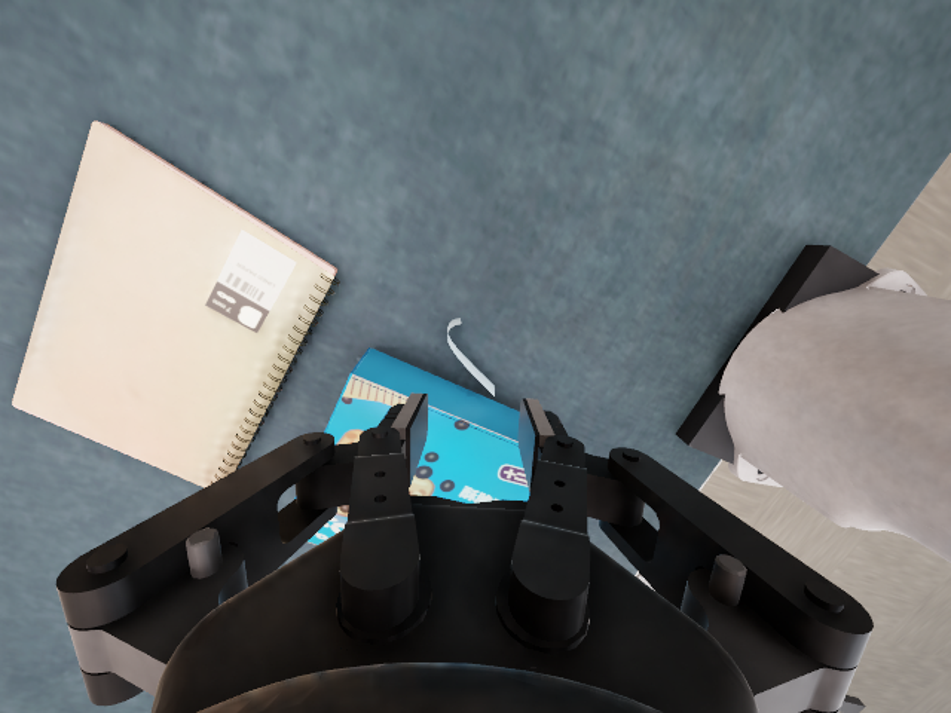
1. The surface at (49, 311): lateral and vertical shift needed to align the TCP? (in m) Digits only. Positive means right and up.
(-0.285, +0.034)
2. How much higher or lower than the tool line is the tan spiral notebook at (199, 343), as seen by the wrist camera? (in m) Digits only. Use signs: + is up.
+0.010
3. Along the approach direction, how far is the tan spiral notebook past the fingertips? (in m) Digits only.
0.106
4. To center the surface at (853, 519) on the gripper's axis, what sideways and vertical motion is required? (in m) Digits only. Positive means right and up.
(+0.229, -0.085)
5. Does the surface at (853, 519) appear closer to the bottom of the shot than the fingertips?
yes
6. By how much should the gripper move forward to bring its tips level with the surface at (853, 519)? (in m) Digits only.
0.051
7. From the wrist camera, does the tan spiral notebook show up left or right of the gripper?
left
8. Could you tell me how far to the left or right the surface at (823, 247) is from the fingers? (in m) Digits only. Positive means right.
+0.240
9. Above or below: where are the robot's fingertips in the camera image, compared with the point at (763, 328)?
below
